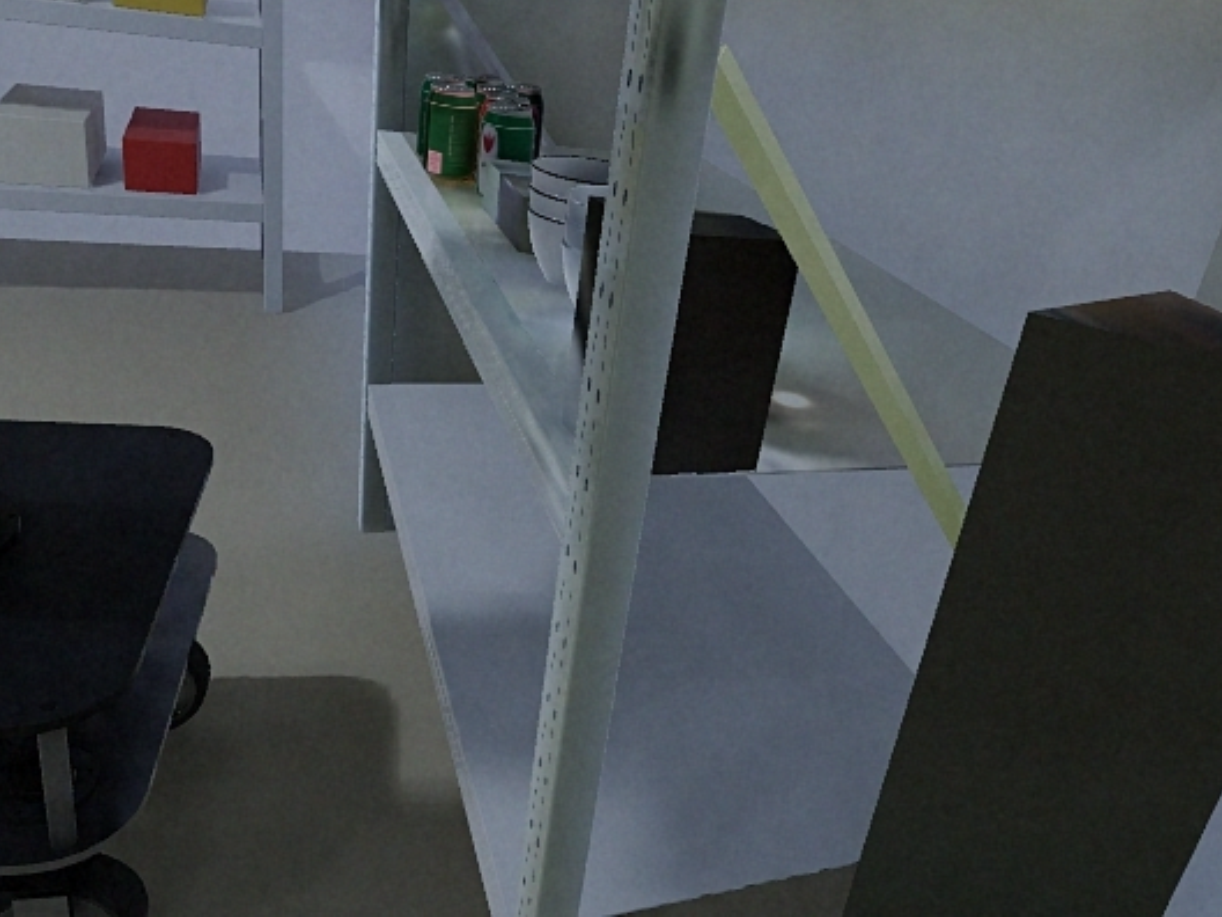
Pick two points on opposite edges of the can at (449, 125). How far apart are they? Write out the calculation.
Physical span ≈ 12.0 cm
Edges: (447, 180), (452, 83)
Apparent span = sqrt((452 - 447)^2 + (180 - 83)^2) = 97 px
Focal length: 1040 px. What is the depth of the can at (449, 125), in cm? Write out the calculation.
Distance = focal length * physical span / apparent span = 1040 * 12.0 / 97 = 128.7 cm
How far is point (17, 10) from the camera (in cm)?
224.9
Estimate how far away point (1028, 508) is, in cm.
60.6
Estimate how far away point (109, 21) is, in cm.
231.9
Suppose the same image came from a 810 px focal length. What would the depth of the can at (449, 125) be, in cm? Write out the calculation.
Distance = focal length * physical span / apparent span = 810 * 12.0 / 97 = 100.2 cm
